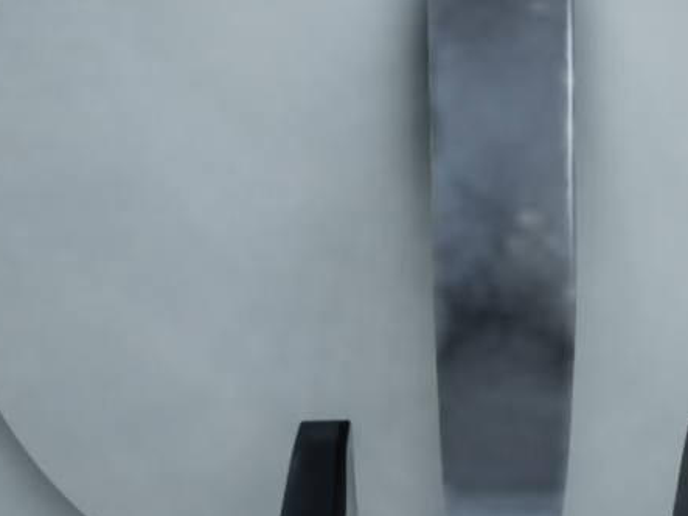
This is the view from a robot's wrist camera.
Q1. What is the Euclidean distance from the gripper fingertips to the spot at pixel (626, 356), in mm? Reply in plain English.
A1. Estimated at 49 millimetres.

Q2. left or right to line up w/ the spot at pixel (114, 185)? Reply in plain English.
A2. Left!

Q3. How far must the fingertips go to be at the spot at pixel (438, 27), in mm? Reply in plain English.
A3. 63 millimetres in a straight line.

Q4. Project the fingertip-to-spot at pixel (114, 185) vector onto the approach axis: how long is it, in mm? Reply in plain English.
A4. 42 millimetres.

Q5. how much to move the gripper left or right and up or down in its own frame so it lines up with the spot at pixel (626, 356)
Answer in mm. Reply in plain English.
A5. The gripper should go 24 millimetres right and 16 millimetres down.

